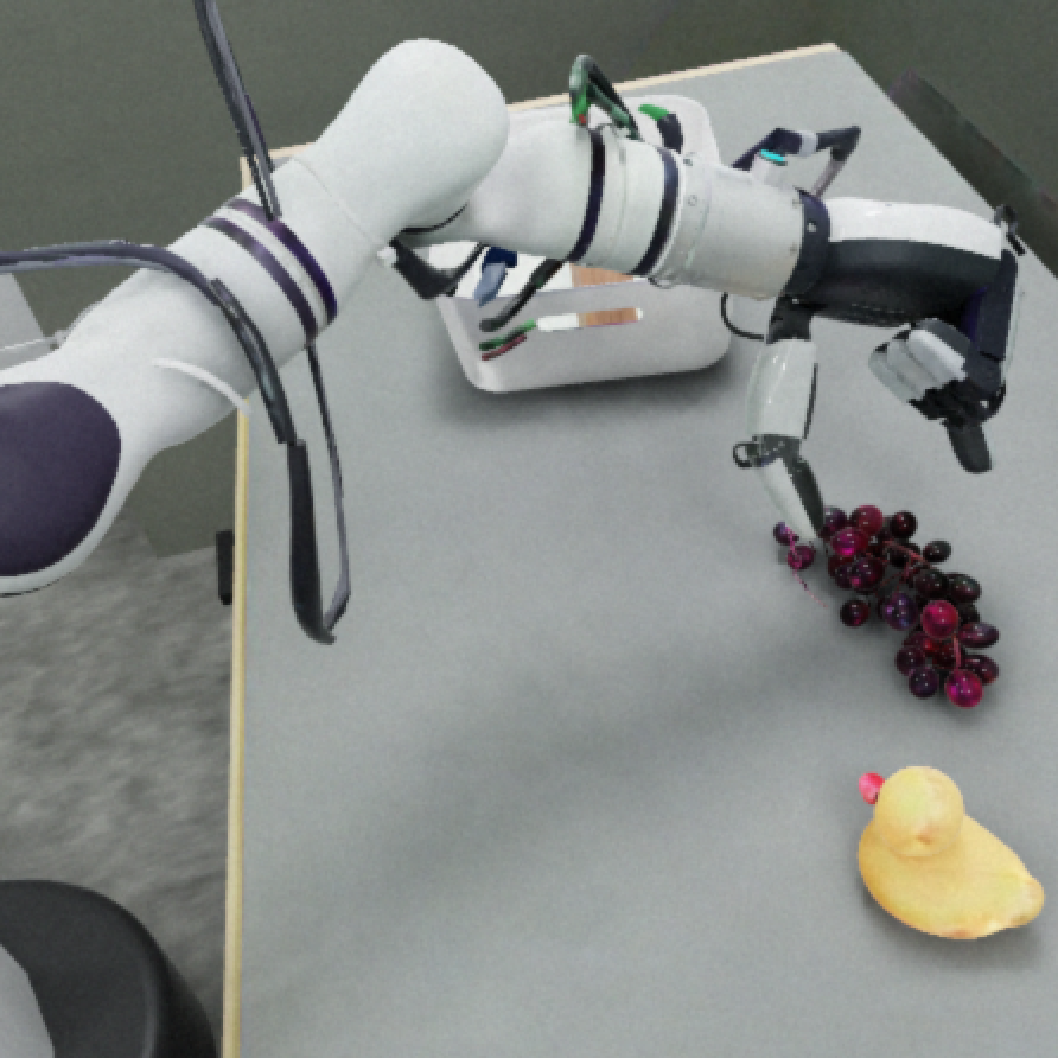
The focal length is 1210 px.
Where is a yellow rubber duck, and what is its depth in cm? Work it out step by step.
Position in the image: (907, 831)
Opposite edges: (861, 778), (992, 932)
Size in the image = √((992 - 861)² + (932 - 778)²) = 202 px
True size ≈ 8.7 cm
Distance from the camera = focal length × true size / size in the image = 1210 × 8.7 / 202 = 52.1 cm
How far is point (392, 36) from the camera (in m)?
1.525
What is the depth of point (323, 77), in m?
1.534
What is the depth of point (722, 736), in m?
0.649
